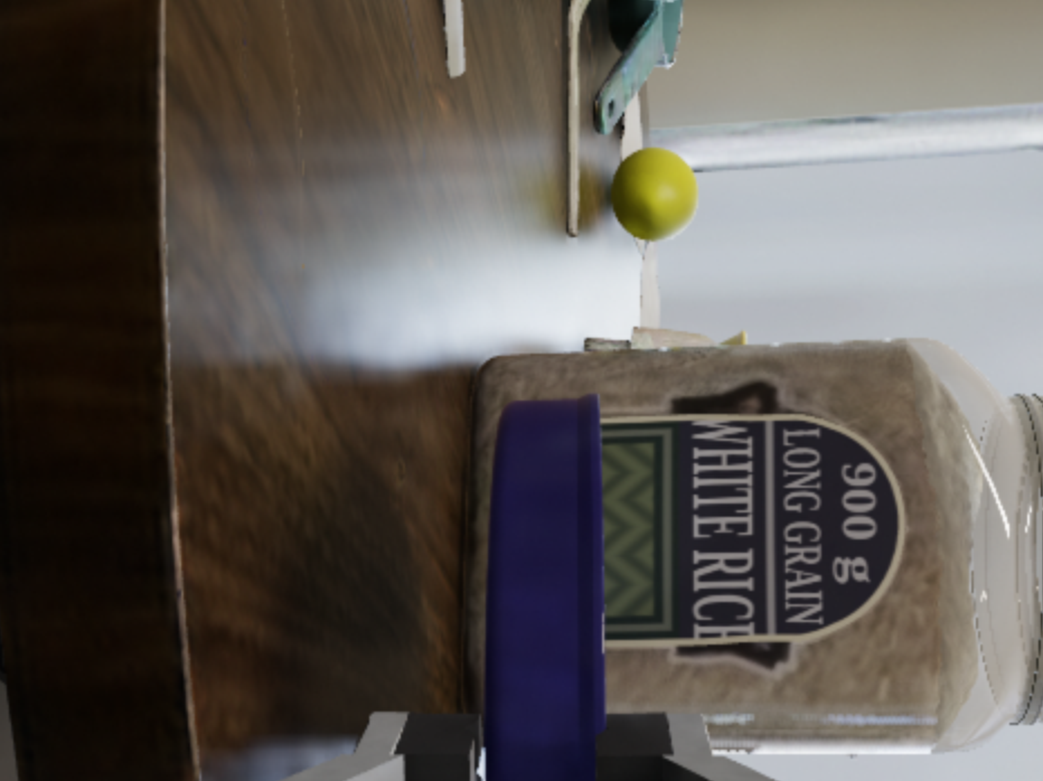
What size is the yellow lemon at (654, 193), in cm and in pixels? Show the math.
True span ≈ 4.6 cm
Edges: (654, 148), (654, 241)
Span in the image = 241 - 148 = 93 px
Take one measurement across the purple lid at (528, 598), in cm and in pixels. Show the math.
True span ≈ 1.6 cm
Edges: (486, 598), (603, 598)
Span in the image = 603 - 486 = 117 px
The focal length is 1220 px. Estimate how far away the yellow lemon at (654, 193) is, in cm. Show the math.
Depth = focal length * true span / span in the image = 1220 * 4.6 / 93 = 60.3 cm
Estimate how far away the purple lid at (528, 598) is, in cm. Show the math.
Depth = focal length * true span / span in the image = 1220 * 1.6 / 117 = 16.7 cm
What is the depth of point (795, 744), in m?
0.280
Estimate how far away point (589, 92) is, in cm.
55.3
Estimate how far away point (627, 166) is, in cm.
60.0
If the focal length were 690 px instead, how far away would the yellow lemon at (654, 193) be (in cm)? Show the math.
Depth = focal length * true span / span in the image = 690 * 4.6 / 93 = 34.1 cm
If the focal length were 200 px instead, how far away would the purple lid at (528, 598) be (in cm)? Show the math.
Depth = focal length * true span / span in the image = 200 * 1.6 / 117 = 2.7 cm
